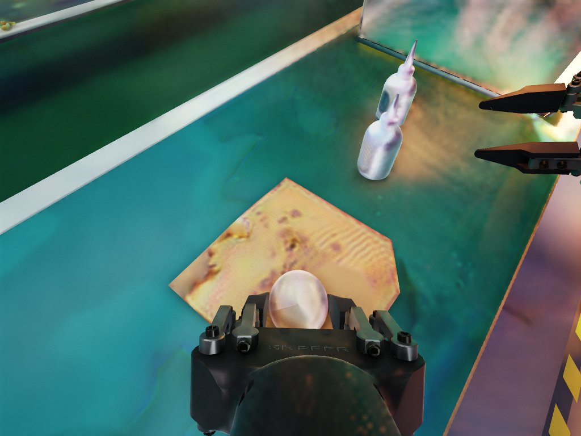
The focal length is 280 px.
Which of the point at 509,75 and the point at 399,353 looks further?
the point at 509,75

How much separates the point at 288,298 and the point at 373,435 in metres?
0.169

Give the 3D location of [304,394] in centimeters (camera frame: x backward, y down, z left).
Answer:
(-6.8, 4.3, -0.3)

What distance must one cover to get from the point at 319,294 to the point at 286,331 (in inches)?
3.86

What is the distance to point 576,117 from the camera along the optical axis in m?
0.245

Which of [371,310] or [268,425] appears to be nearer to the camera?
[268,425]

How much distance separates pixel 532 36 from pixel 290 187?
1.182 feet

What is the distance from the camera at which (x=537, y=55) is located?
357 millimetres

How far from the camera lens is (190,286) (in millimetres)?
246

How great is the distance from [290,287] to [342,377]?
153 mm

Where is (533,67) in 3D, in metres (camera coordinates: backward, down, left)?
(-0.366, -0.196, -0.318)

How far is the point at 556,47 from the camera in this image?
34.1 centimetres

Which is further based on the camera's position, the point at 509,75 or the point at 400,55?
the point at 400,55

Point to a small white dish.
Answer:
(291,298)

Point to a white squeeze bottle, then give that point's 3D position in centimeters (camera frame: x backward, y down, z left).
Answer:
[380, 152], at (-28.8, -6.7, -9.3)

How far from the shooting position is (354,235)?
27.8cm

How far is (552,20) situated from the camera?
329mm

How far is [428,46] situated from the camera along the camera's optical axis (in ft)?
1.430

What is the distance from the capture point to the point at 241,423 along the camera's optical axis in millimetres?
70
